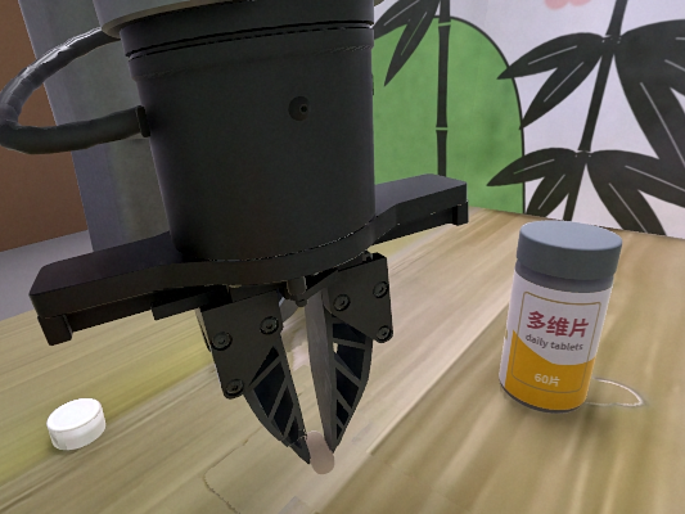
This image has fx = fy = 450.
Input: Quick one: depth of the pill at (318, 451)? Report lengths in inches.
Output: 7.3
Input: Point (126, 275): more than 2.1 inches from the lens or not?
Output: Yes
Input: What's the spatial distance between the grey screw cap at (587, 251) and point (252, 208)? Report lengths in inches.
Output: 7.4
